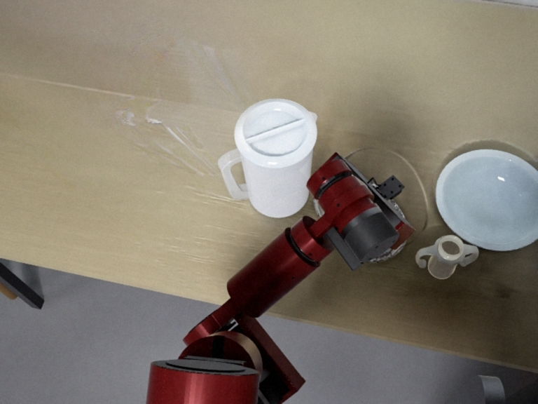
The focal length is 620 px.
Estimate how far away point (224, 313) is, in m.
0.815
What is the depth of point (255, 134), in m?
1.020
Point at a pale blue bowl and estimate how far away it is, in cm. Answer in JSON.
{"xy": [497, 196], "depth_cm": 116.8}
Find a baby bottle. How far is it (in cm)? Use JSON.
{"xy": [451, 248], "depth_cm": 108.6}
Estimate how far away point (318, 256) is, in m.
0.762
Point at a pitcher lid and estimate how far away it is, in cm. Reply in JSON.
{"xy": [289, 134], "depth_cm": 101.7}
